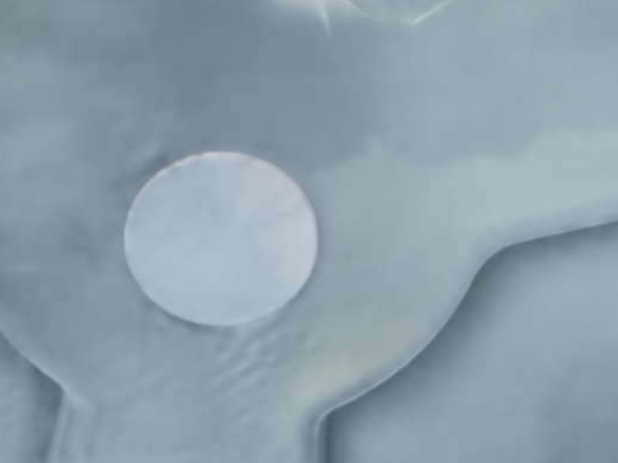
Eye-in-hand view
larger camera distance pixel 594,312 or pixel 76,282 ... pixel 594,312
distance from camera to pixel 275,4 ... 0.10 meters
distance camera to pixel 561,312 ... 0.15 meters
